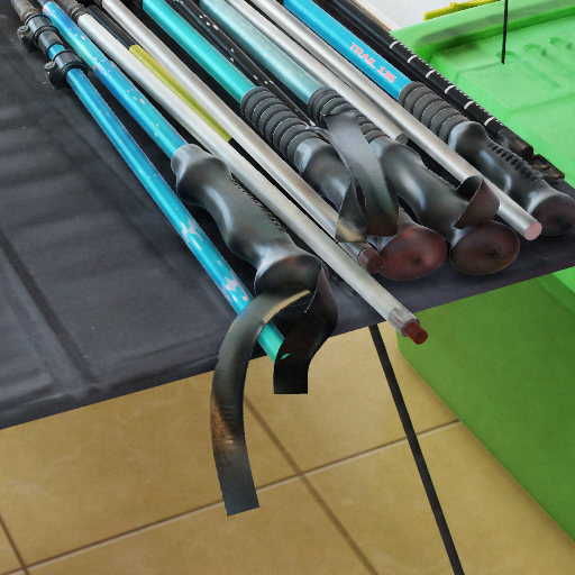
distance the black pole @ 420,70 to the blue hiking pole @ 285,279: 32.8cm.
the silver hiking pole @ 437,151–point 503,101 distance: 43.9cm.
farther from lens, the blue hiking pole @ 285,279 or the black pole @ 420,70: The black pole.
depth margin point 503,101 over the silver hiking pole @ 437,151: 41.7cm.
closest between point 321,121 and point 528,396: Point 321,121.
